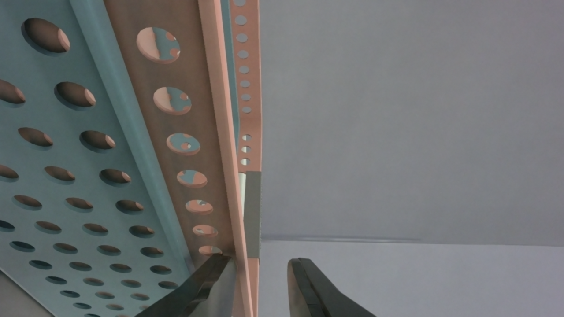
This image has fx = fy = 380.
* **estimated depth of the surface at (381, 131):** 0.61m
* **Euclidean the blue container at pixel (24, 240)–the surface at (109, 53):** 0.10m
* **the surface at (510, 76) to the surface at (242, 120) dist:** 0.41m
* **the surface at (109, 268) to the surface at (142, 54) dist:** 0.11m
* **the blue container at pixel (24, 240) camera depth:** 0.14m
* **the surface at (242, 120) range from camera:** 0.36m
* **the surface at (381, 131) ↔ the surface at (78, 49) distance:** 0.57m
